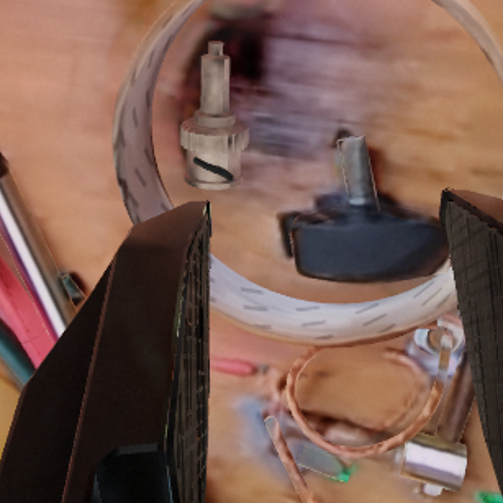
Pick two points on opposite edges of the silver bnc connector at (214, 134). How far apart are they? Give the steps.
Actual span ≈ 3.1 cm
Edges: (214, 40), (214, 190)
Span in pixels = 190 - 40 = 150 px
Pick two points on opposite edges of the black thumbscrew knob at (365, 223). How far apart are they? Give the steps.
Actual span ≈ 3.2 cm
Edges: (350, 137), (376, 284)
Span in pixels = √((376 - 350)² + (284 - 137)²) = 149 px
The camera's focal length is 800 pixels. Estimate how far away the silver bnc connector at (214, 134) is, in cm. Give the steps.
Distance from the camera = focal length × actual span / span in pixels = 800 × 3.1 / 150 = 16.5 cm
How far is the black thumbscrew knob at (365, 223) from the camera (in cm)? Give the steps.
Distance from the camera = focal length × actual span / span in pixels = 800 × 3.2 / 149 = 17.2 cm
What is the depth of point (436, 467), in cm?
18.1
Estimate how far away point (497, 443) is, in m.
0.087
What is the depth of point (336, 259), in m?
0.170
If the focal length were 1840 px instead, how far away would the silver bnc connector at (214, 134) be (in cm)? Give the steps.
Distance from the camera = focal length × actual span / span in pixels = 1840 × 3.1 / 150 = 38.0 cm
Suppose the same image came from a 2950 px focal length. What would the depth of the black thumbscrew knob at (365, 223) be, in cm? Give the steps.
Distance from the camera = focal length × actual span / span in pixels = 2950 × 3.2 / 149 = 63.4 cm
